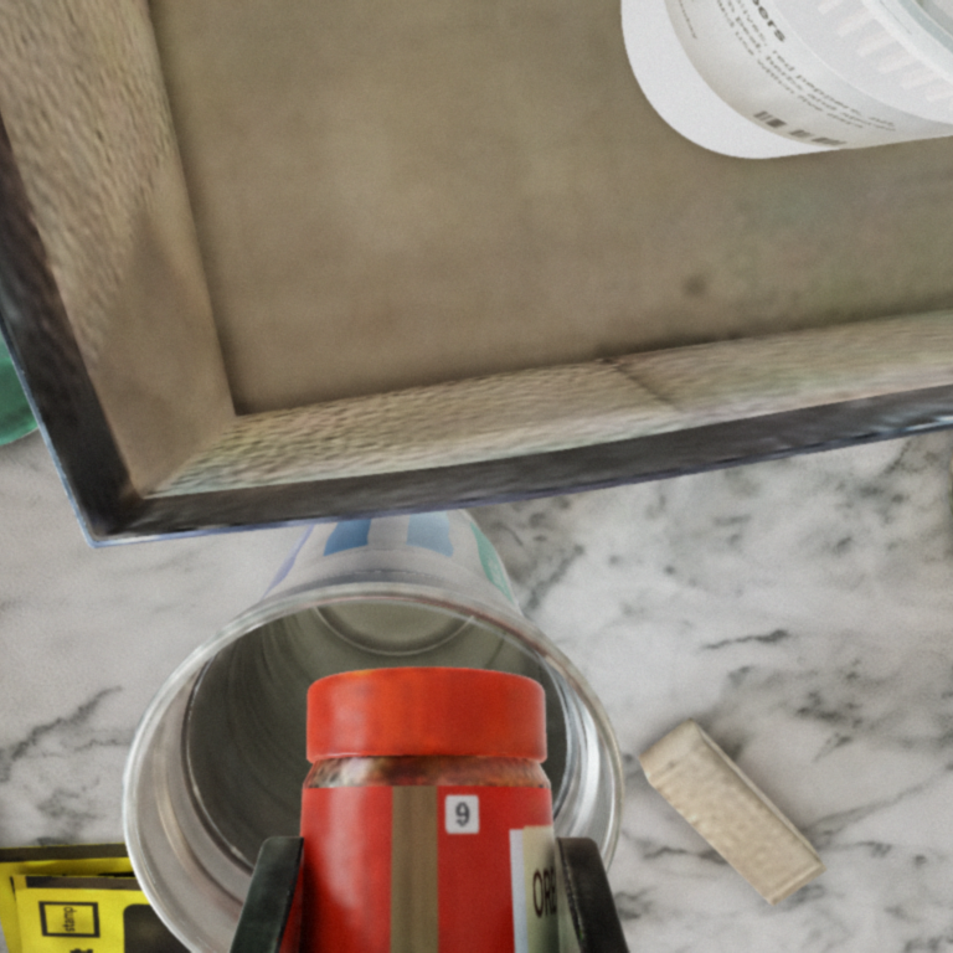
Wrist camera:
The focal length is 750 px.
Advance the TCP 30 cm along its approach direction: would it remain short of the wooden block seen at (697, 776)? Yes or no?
no
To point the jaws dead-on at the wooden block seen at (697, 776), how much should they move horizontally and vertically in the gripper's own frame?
right by 9.6 cm / down by 7.5 cm
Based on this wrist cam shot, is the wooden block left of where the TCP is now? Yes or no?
no
